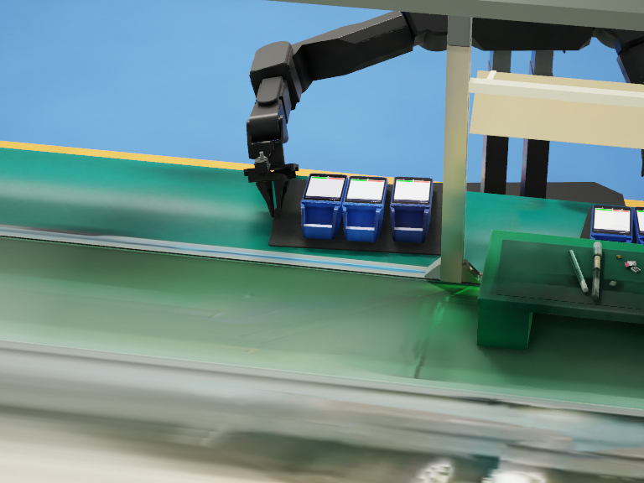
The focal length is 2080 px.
Q1. what is distance of the spot at 599,366 to the camera
A1. 3.7 m

Q2. How far is the spot at 501,331 from where the picture was taken?
A2. 3.8 m

Q3. distance camera the spot at 608,162
A3. 5.8 m

Q4. Measure the straight-line distance from the spot at 633,178 to the spot at 280,303.
A4. 2.0 m

Q5. Can you tell how far the spot at 145,216 is from the camera?
A5. 4.2 m

Q6. So which is further, the spot at 280,303 or the spot at 633,178?
A6. The spot at 633,178

